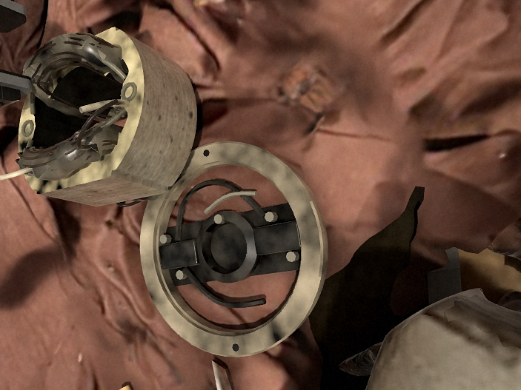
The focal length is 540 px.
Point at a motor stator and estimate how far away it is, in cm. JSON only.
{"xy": [137, 167], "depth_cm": 25.3}
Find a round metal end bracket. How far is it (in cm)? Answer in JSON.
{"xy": [253, 235], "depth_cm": 27.4}
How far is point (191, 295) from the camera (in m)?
0.305
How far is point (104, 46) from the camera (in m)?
0.256
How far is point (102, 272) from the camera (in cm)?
33.3
